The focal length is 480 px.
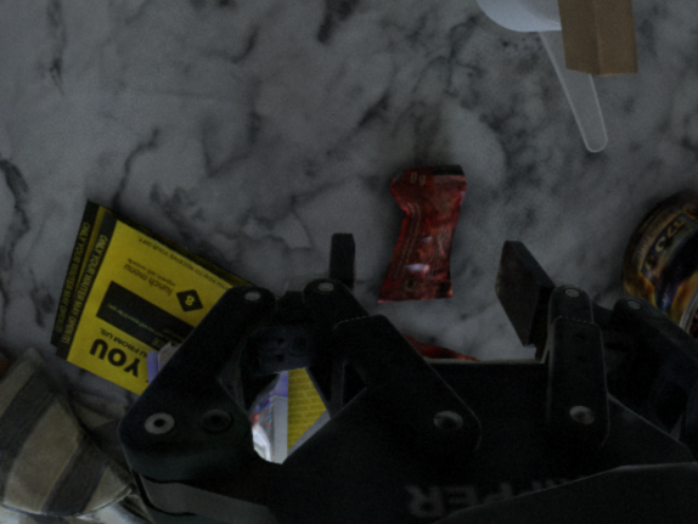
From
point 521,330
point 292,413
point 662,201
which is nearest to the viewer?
point 521,330

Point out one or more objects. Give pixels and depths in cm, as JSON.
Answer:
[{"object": "small red package", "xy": [418, 276], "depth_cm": 22.1}, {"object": "translucent plastic scoop", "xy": [530, 3], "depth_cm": 13.5}]

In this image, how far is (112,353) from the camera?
244 mm

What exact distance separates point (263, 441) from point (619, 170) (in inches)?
9.23

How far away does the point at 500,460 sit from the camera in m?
0.075

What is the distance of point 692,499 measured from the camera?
0.036 meters

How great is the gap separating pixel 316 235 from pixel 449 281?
6.6cm

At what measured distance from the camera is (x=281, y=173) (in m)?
0.209

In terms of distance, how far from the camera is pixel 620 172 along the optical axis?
208 millimetres

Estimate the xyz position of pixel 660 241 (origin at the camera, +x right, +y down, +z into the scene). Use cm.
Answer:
(15.0, -1.1, 19.9)

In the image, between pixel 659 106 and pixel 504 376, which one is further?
pixel 659 106

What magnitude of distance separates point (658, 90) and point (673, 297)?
3.87 inches

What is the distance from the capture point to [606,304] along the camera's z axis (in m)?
0.240

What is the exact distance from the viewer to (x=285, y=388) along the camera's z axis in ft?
0.803

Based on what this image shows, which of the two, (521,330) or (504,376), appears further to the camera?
(521,330)

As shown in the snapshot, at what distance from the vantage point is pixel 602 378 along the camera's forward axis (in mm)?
85

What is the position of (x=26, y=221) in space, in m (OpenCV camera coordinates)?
(-0.171, -0.022, 0.216)

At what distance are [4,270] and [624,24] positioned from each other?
0.310 metres
